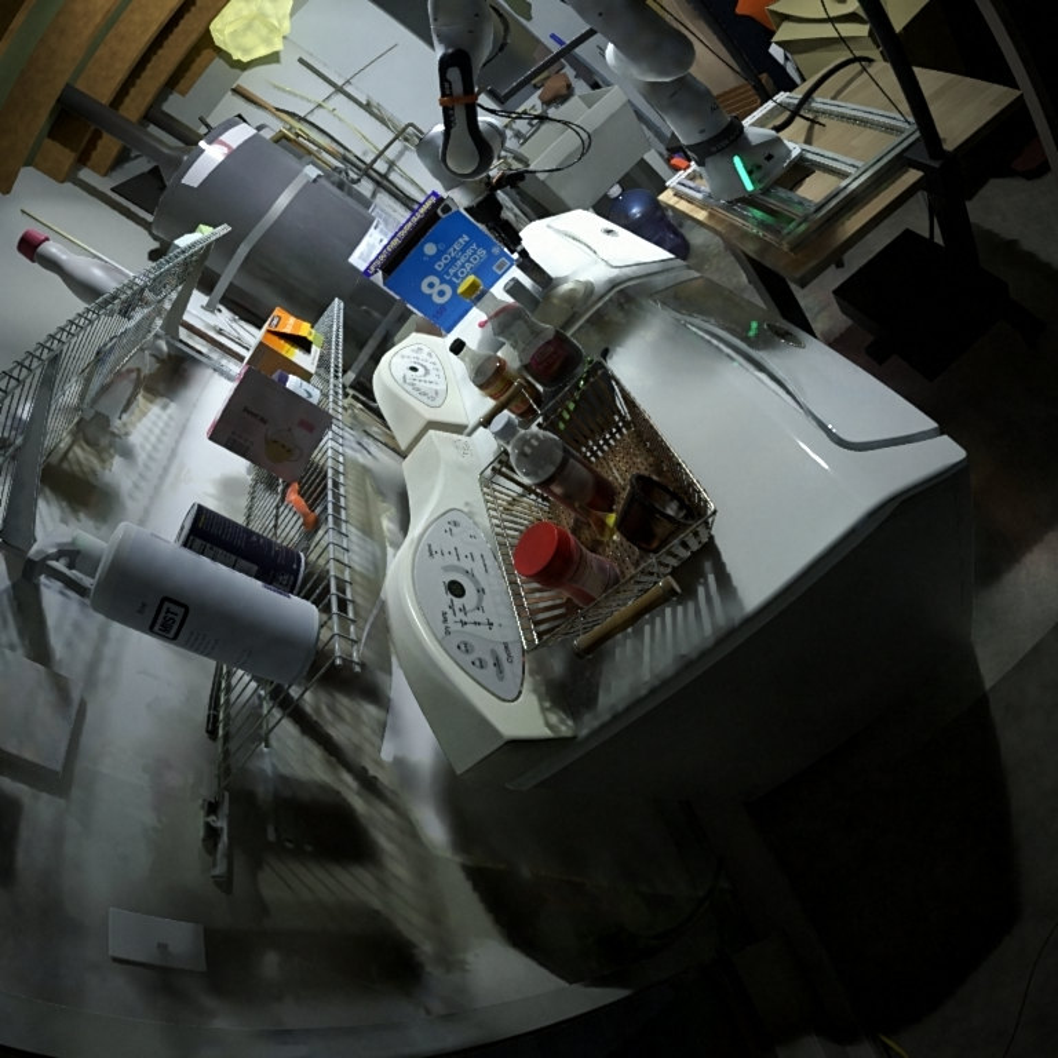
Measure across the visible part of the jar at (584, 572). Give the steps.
Physical size ≈ 5.6 cm
Edge pixels: (571, 597), (595, 555)
Apparent size = √((595 − 571)² + (597 − 555)²) = 48 px
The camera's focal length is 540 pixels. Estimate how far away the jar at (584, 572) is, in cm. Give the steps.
Distance = focal length × physical size ÷ apparent size = 540 × 5.6 ÷ 48 = 63.0 cm
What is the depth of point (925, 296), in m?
1.096
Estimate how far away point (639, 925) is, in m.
0.855
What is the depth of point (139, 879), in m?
0.373
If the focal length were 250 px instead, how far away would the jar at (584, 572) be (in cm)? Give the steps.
Distance = focal length × physical size ÷ apparent size = 250 × 5.6 ÷ 48 = 29.2 cm
